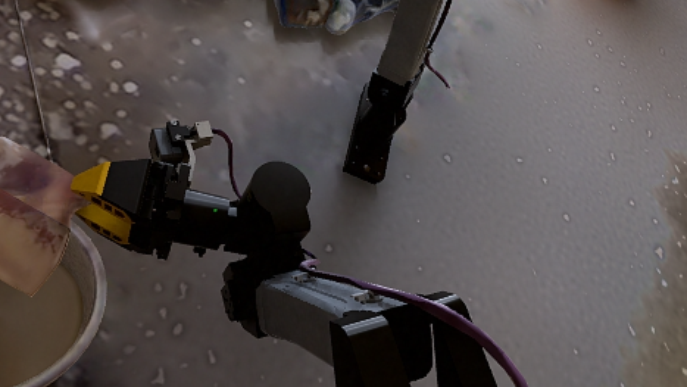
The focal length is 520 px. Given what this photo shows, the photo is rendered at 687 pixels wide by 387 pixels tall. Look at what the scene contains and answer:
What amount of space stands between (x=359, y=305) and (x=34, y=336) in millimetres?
346

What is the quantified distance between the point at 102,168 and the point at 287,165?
0.167m

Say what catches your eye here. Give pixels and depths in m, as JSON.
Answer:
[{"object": "thin stained square sheet", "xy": [13, 227], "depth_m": 0.461}]

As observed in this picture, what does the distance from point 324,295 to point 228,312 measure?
0.148 meters

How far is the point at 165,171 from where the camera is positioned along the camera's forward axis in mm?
508

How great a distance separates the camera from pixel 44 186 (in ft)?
1.592

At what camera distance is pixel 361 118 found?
90.6 cm

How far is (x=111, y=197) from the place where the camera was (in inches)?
18.23

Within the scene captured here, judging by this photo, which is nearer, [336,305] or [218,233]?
[336,305]

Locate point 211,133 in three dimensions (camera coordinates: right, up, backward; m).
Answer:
(-0.140, 0.063, -0.554)

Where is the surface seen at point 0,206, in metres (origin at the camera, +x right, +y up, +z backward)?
(-0.305, -0.012, -0.463)

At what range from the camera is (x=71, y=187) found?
0.475 m

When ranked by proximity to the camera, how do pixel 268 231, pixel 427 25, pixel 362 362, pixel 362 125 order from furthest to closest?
1. pixel 362 125
2. pixel 427 25
3. pixel 268 231
4. pixel 362 362

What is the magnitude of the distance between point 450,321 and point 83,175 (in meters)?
0.359

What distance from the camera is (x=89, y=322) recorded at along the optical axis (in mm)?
455

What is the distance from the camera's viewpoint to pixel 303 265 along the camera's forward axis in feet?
1.522

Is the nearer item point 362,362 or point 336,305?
point 362,362

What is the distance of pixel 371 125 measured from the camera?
874 mm
